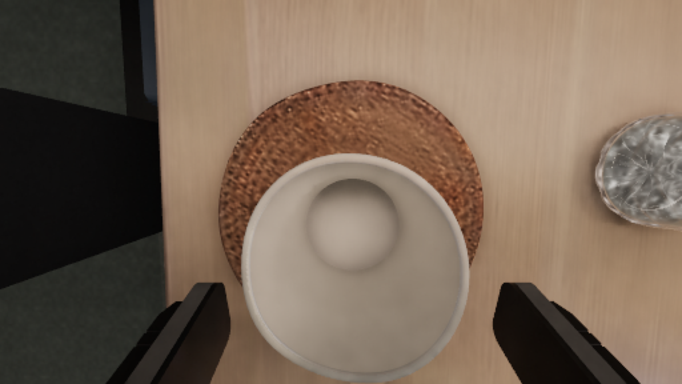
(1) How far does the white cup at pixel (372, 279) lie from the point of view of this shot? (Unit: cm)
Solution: roughly 15.3 centimeters
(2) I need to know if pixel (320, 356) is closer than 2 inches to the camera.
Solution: no
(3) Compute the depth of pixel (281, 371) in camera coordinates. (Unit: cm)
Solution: roughly 18.7 centimeters
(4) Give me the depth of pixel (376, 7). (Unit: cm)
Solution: roughly 16.6 centimeters
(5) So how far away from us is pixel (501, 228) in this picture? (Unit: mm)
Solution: roughly 176 millimeters
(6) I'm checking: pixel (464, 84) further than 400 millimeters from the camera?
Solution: no
